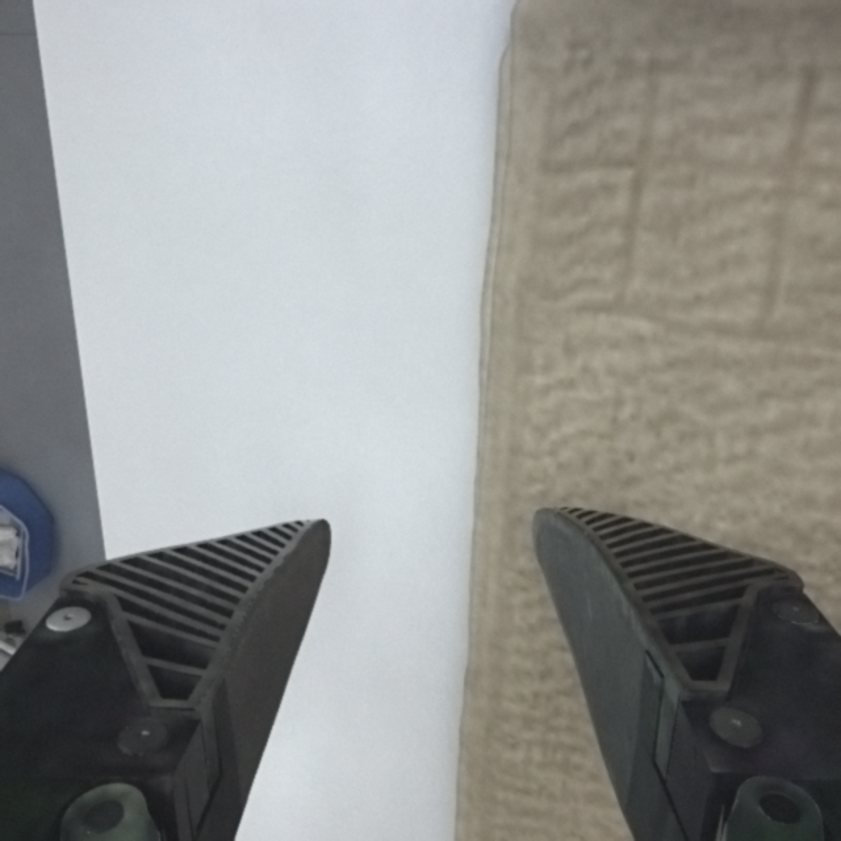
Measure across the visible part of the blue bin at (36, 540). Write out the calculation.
Physical size ~ 25.6 cm
Edge pixels: (26, 482), (26, 592)
Size in the image = 592 - 482 = 110 px
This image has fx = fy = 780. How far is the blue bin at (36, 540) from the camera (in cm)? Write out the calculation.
Distance from the camera = focal length * physical size / size in the image = 780 * 25.6 / 110 = 181.5 cm
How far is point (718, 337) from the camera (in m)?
0.164
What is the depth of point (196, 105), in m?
0.221
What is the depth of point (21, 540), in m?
1.809
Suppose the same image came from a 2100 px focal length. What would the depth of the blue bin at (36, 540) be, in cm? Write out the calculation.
Distance from the camera = focal length * physical size / size in the image = 2100 * 25.6 / 110 = 488.7 cm
